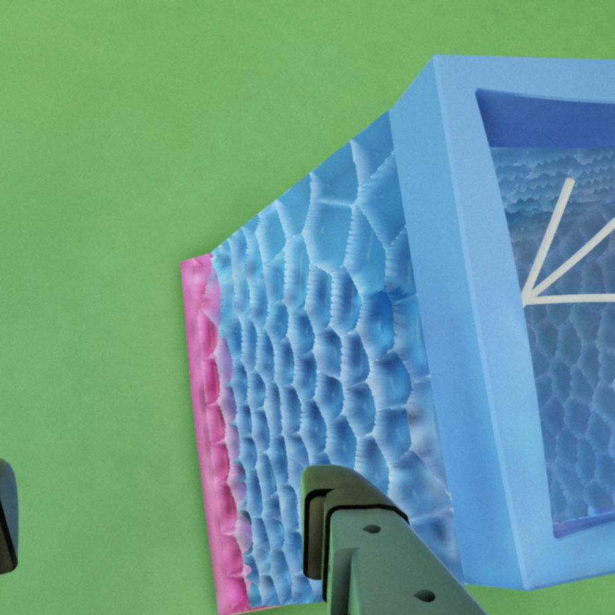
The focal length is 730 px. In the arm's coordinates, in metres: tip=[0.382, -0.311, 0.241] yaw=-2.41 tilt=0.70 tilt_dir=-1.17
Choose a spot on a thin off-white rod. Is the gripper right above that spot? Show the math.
Thin off-white rod: pixel (559, 206)
Going straight down, the gripper lands at: (98, 478)
Gap right in the picture ≈ 0.105 m
Gap up in the picture ≈ 0.067 m
Picture right, in the arm's axes = (cos(yaw), sin(yaw)) = (cos(-2.41), sin(-2.41)) = (-0.744, -0.668)
Picture up, in the arm's axes = (-sin(yaw), cos(yaw)) = (0.668, -0.744)
Move = gap right * picture right + gap up * picture up = 0.105 * (-0.744, -0.668) + 0.067 * (0.668, -0.744) = (-0.033, -0.120) m
Target = tip + move = (0.382, -0.311) + (-0.033, -0.120) = (0.349, -0.431) m
Distance to move = sqrt((-0.033)^2 + (-0.120)^2) = 0.124 m
Lined up (within 0.02 m)? 0.124 >= 0.02, so no
